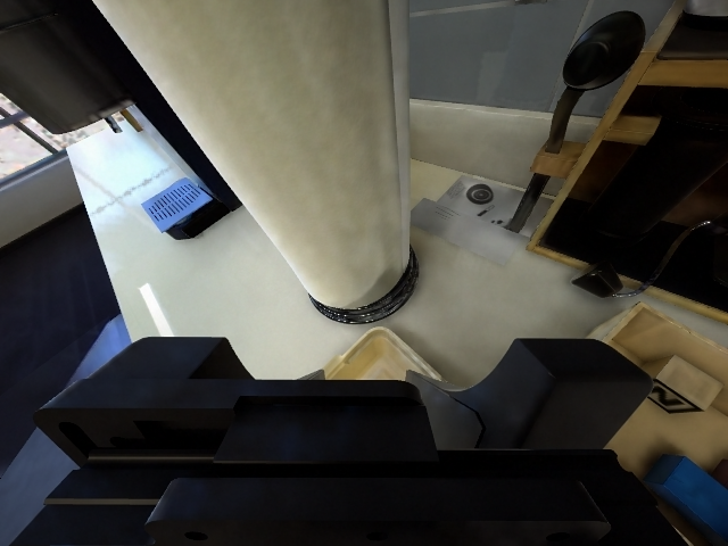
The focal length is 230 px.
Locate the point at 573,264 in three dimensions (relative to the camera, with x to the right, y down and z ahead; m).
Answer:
(0.257, -0.010, 0.277)

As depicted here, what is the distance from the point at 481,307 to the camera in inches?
10.86

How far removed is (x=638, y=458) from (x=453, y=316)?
6.82 inches

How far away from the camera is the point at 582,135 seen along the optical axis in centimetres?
28.3

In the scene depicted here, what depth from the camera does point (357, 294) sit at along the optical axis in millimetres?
238

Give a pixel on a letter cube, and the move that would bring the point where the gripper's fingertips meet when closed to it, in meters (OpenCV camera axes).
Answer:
(673, 390), offset (0.240, 0.024, 0.025)

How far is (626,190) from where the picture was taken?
8.71 inches

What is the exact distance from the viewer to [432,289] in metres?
0.302

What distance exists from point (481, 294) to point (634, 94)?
0.723ft

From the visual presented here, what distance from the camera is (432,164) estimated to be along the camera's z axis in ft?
1.503

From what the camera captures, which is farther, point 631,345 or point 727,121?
point 631,345

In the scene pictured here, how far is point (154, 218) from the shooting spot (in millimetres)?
471

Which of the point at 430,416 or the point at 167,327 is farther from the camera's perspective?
the point at 167,327

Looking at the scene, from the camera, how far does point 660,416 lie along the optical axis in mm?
190

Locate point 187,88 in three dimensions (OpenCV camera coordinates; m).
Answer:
(-0.078, -0.081, 0.100)

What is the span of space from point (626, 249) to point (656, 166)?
4.32 inches

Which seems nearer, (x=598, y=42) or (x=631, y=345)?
(x=598, y=42)

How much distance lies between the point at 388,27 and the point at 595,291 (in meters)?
0.306

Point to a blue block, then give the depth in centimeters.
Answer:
(687, 491), 15.4 centimeters

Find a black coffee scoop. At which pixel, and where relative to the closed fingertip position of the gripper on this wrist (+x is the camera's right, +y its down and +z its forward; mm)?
[594, 61], offset (168, -222, 15)
